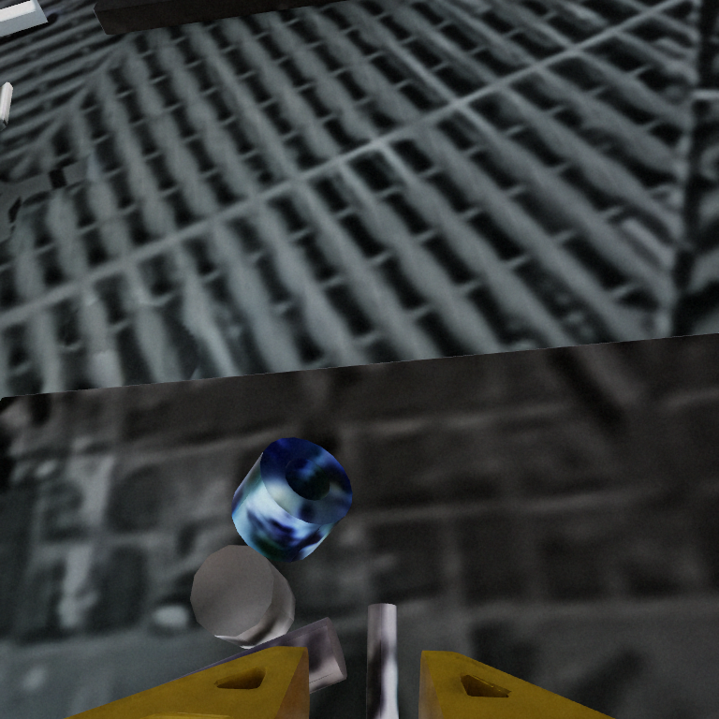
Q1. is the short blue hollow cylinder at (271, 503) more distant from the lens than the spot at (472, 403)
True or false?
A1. false

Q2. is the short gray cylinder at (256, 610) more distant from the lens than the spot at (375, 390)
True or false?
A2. false

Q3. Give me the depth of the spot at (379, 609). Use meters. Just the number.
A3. 0.097

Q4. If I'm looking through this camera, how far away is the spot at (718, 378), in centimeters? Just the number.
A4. 11.4

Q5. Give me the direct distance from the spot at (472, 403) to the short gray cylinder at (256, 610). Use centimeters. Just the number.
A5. 5.7

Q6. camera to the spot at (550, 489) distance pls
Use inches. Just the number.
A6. 4.3

